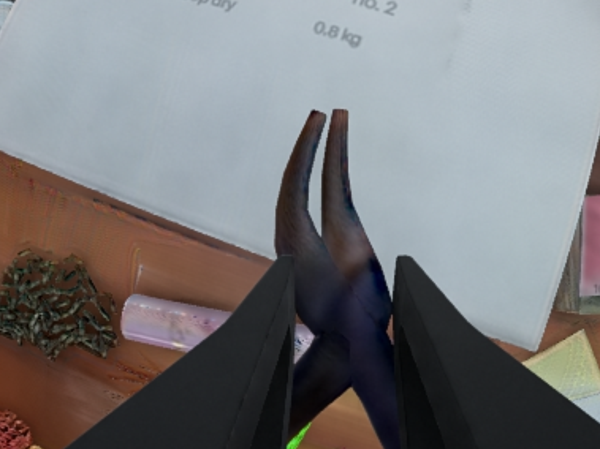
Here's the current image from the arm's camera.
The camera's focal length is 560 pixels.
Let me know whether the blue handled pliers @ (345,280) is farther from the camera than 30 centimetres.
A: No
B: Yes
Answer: A
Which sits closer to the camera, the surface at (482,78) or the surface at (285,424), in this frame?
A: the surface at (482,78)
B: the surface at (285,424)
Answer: B
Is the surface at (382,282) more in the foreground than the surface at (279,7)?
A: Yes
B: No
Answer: A
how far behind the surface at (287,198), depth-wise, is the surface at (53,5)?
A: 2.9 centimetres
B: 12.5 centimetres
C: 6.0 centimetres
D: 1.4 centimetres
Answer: B
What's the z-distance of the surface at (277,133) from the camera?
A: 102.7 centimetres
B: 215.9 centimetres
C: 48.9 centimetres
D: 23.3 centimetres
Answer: D
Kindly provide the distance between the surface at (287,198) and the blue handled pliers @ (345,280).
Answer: 2.2 centimetres
